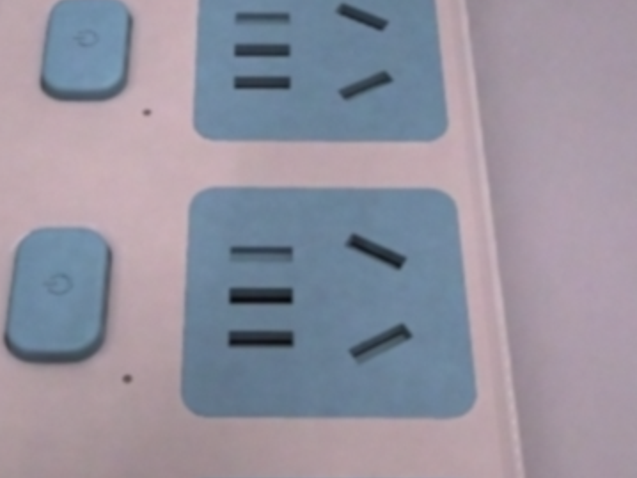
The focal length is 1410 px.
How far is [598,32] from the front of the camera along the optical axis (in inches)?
9.55

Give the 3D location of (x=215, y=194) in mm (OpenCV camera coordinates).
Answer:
(-13, -6, 180)

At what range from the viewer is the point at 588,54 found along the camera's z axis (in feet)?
0.785

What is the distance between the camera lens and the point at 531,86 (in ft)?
0.769

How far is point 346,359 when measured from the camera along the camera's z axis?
166 mm

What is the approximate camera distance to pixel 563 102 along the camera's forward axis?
232mm

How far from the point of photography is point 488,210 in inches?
7.09

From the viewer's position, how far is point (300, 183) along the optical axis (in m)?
0.182

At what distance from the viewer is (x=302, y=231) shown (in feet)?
0.582

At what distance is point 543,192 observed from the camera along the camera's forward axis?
221mm

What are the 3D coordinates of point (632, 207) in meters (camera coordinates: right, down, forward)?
(0.048, -0.005, 0.219)

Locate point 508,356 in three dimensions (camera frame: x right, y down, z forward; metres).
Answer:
(0.022, 0.014, 0.167)
